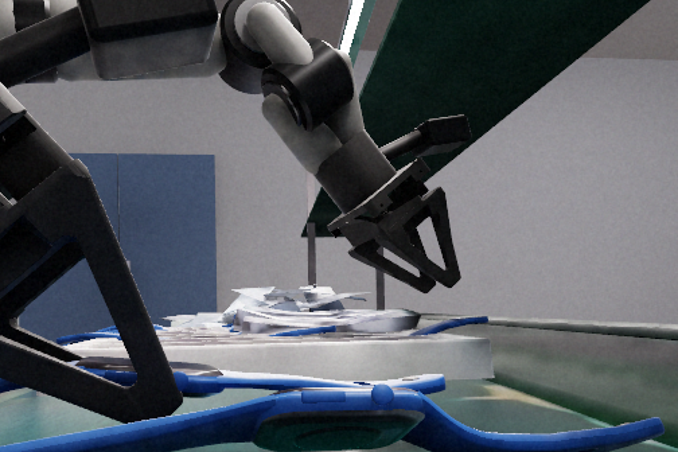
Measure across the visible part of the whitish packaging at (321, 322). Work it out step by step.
Real span ≈ 16.8 cm
Edge pixels: (242, 327), (419, 318)
Span in pixels = √((419 - 242)² + (327 - 318)²) = 177 px
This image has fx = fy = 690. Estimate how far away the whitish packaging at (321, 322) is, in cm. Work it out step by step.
Distance = focal length · real span / span in pixels = 690 · 16.8 / 177 = 65.5 cm
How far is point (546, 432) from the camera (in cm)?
28.3
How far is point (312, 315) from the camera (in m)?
0.772
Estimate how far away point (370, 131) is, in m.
1.573
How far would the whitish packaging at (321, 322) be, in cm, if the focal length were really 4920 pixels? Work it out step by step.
Distance = focal length · real span / span in pixels = 4920 · 16.8 / 177 = 467.0 cm
